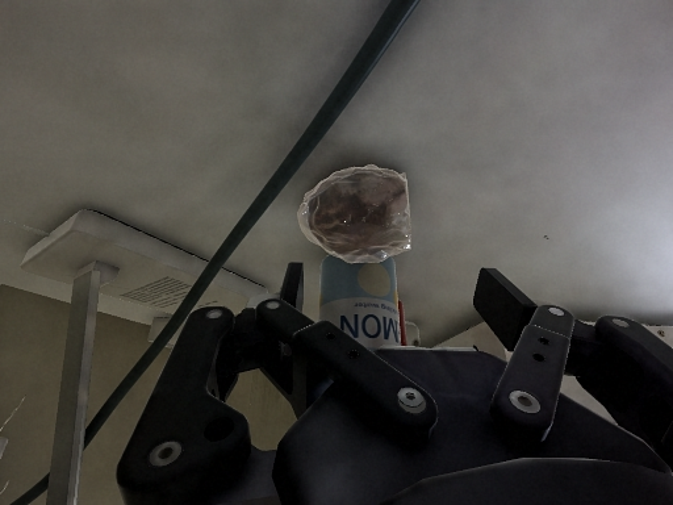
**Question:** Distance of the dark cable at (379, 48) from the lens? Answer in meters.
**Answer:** 0.118

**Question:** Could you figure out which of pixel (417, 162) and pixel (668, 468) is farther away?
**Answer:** pixel (417, 162)

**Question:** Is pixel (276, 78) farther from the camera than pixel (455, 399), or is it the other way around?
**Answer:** pixel (276, 78)

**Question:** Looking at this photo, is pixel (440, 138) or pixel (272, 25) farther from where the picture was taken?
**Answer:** pixel (440, 138)

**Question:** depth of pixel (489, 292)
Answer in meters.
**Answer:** 0.149

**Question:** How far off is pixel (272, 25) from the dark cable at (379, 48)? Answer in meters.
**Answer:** 0.043

